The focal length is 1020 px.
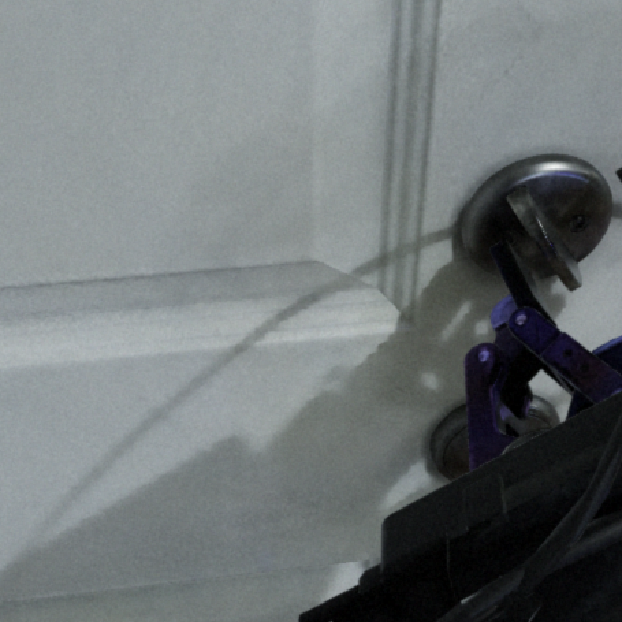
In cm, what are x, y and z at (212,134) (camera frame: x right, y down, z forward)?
(-3.6, -6.5, 37.5)

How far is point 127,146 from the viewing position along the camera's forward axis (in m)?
0.374

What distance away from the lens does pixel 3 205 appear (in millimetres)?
385

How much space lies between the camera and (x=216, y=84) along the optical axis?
36.1 centimetres

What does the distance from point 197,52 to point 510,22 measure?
0.111 metres

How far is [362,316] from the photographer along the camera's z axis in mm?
454

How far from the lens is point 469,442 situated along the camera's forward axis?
1.152 feet

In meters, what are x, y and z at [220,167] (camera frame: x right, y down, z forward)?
(-0.034, -0.054, 0.385)

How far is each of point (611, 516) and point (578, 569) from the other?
2.7 cm

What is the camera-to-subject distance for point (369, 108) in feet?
1.268

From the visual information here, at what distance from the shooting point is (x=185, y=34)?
0.346 m

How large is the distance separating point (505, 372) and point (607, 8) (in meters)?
0.135

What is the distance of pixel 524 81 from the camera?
37.6 cm

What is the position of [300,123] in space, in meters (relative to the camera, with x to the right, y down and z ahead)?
(-0.004, -0.069, 0.376)

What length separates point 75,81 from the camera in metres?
0.353
